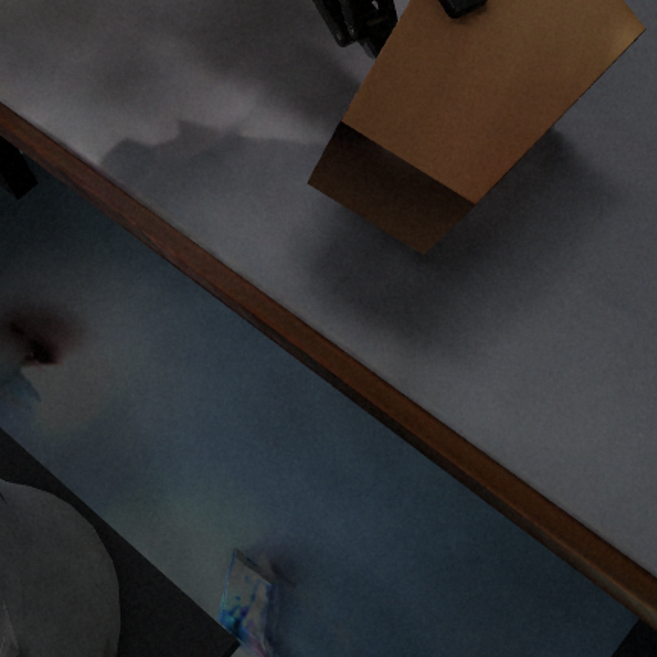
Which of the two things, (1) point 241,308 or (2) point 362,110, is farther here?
(1) point 241,308

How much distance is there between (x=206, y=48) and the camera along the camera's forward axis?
2.150ft

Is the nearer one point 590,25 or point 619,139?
point 590,25

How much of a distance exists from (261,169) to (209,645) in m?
0.27

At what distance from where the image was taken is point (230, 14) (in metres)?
0.67

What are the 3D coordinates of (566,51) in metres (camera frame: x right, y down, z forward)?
(0.113, -0.131, 0.479)

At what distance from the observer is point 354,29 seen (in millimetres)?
553

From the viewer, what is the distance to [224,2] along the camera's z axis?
67.3cm

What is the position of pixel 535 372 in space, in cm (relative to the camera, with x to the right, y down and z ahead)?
(10.7, 2.3, 52.9)

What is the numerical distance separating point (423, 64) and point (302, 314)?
6.23 inches

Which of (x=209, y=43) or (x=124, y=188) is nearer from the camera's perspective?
(x=124, y=188)

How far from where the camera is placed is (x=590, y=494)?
49.7 centimetres

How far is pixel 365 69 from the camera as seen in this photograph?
63.4 cm

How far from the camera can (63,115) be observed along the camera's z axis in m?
0.64

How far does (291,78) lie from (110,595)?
1.076 ft

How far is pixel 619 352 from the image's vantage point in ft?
1.74
